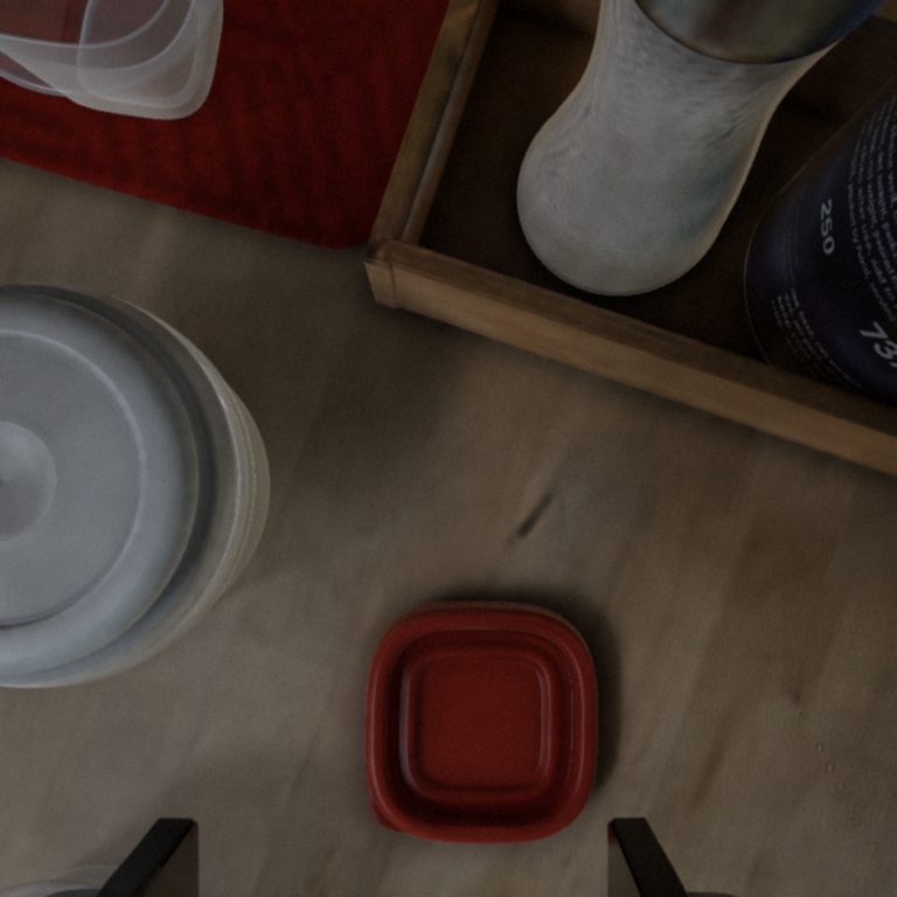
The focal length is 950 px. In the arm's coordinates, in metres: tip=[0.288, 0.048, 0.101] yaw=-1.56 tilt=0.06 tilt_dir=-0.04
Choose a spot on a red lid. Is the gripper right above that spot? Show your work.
Red lid: pixel (501, 729)
Spot straight below the gripper: (418, 740)
Error right in the picture ≈ 0.024 m
Error up in the picture ≈ 0.003 m
Picture right, in the arm's axes = (cos(yaw), sin(yaw)) = (cos(-1.56), sin(-1.56)) = (0.011, -1.000)
Picture up, in the arm's axes = (-sin(yaw), cos(yaw)) = (1.000, 0.011)
Move = error right × picture right + error up × picture up = 0.024 × (0.011, -1.000) + 0.003 × (1.000, 0.011) = (0.003, -0.024) m
New position = tip + move = (0.288, 0.048) + (0.003, -0.024) = (0.291, 0.024) m
Length of the move = √(0.003² + (-0.024)²) = 0.024 m
Lined up (within 0.02 m)? 0.024 ≥ 0.02, so no
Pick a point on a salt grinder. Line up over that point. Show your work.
Salt grinder: pixel (624, 208)
Spot straight below the gripper: (418, 740)
Error right in the picture ≈ 0.049 m
Error up in the picture ≈ 0.137 m
Picture right, in the arm's axes = (cos(yaw), sin(yaw)) = (cos(-1.56), sin(-1.56)) = (0.011, -1.000)
Picture up, in the arm's axes = (-sin(yaw), cos(yaw)) = (1.000, 0.011)
Move = error right × picture right + error up × picture up = 0.049 × (0.011, -1.000) + 0.137 × (1.000, 0.011) = (0.138, -0.047) m
New position = tip + move = (0.288, 0.048) + (0.138, -0.047) = (0.426, 0.001) m
Length of the move = √(0.138² + (-0.047)²) = 0.146 m
Lined up before the move (within 0.02 m)? 0.146 ≥ 0.02, so no
